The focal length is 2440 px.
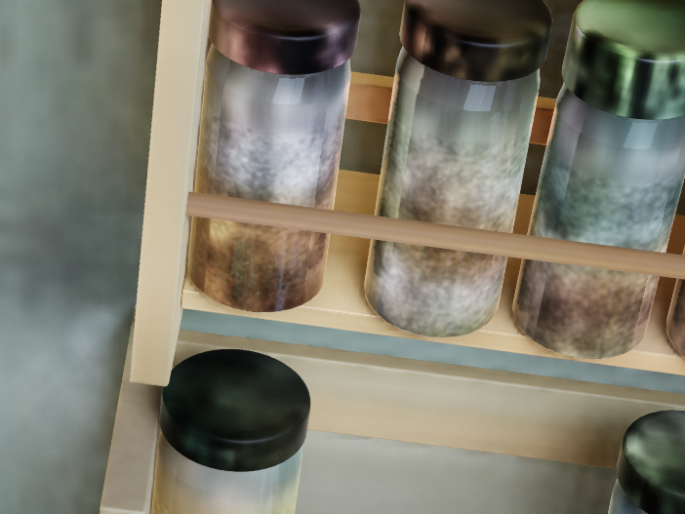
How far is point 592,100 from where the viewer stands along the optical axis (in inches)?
27.19

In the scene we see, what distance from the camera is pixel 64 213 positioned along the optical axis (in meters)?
0.83

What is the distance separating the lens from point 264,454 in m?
0.78

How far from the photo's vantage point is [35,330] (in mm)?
857

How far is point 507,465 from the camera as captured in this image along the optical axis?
2.905ft

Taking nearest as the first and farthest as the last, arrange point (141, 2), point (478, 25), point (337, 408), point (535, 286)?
point (478, 25)
point (535, 286)
point (141, 2)
point (337, 408)

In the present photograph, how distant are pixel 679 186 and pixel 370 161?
0.443ft

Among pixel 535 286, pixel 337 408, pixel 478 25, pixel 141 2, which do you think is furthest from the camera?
pixel 337 408

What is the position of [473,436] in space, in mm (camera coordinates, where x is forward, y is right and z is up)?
(864, 46, -64)

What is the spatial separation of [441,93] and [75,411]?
0.24 m

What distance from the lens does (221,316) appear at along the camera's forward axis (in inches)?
33.53

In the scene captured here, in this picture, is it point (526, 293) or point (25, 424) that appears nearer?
point (526, 293)

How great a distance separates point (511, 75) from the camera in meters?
0.69

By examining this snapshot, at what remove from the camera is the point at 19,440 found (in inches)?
34.84

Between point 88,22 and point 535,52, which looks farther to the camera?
point 88,22

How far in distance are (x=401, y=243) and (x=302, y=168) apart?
0.04m

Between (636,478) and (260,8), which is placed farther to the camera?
(636,478)

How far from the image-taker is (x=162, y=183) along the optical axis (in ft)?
2.29

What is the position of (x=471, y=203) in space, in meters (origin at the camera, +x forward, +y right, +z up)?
(0.710, 0.038, 0.016)

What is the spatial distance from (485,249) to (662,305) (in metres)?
0.09

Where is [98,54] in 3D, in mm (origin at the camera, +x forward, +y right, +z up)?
(795, -79, 66)

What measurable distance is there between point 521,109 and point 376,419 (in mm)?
195

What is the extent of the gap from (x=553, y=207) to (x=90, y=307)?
0.20 m
